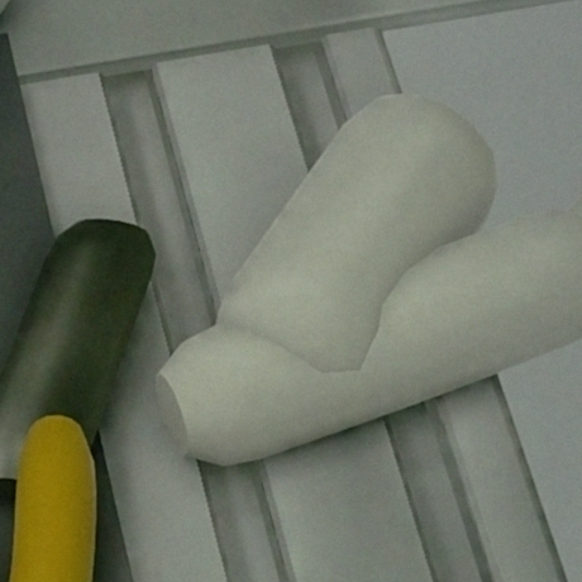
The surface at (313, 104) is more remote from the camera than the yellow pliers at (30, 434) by 8.8 centimetres.
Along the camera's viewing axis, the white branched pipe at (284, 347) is 58.3 centimetres out.
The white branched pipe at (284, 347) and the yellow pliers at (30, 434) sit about 4.1 centimetres from each other.
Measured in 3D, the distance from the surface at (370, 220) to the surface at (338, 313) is 1.9 centimetres.
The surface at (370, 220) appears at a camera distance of 59.4 centimetres.
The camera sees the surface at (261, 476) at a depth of 59.2 centimetres.
